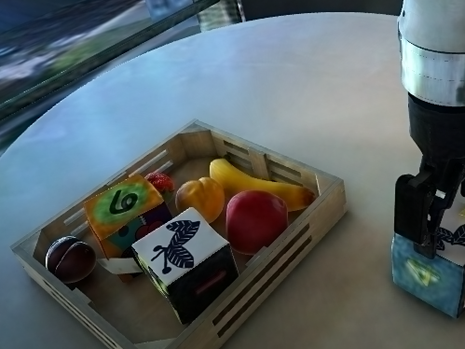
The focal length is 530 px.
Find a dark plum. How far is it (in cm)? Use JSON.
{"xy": [74, 263], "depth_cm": 61.5}
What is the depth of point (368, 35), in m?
1.068
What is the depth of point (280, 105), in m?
0.906
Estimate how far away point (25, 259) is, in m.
0.620
